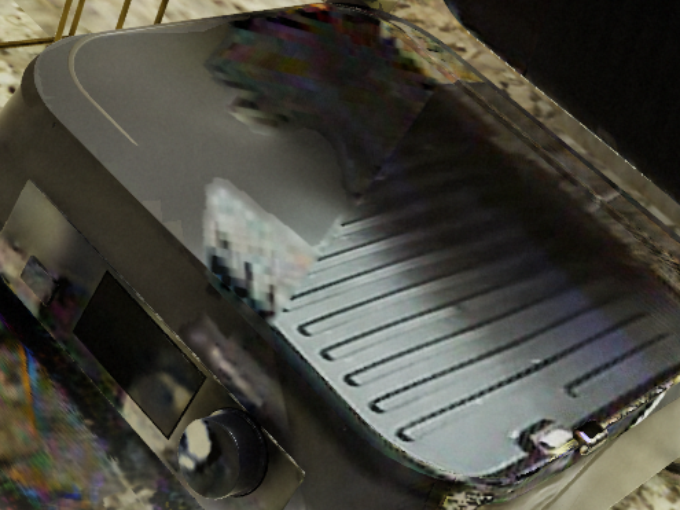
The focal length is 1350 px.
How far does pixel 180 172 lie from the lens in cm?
55.6

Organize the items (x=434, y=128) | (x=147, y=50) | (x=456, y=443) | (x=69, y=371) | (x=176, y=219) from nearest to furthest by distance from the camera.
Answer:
1. (x=456, y=443)
2. (x=176, y=219)
3. (x=69, y=371)
4. (x=147, y=50)
5. (x=434, y=128)

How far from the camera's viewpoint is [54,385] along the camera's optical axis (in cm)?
57.0

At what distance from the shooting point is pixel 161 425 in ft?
1.734

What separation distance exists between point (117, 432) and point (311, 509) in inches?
4.33

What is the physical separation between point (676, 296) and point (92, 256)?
27.3 centimetres

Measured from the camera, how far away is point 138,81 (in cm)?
59.7

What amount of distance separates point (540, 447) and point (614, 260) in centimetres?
15.6

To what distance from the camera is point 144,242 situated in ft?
1.735

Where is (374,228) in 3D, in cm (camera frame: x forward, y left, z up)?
(57.5, -1.5, 1.1)

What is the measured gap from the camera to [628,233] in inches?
26.02

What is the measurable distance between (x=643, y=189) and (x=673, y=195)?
8.6cm

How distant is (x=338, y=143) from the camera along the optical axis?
621mm

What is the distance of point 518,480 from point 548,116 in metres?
0.376

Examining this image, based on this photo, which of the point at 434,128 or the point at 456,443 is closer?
the point at 456,443

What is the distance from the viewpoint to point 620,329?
0.590 m

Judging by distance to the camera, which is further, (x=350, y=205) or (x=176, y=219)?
(x=350, y=205)

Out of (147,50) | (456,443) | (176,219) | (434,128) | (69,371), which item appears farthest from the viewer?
(434,128)

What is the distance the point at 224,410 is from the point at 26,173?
0.138 m

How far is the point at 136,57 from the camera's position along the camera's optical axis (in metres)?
0.612

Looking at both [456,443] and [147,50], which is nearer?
[456,443]

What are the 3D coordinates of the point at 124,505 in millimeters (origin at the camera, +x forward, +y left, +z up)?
(536, 84, -98)

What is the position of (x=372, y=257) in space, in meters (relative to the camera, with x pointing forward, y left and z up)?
(0.557, -0.014, -0.001)
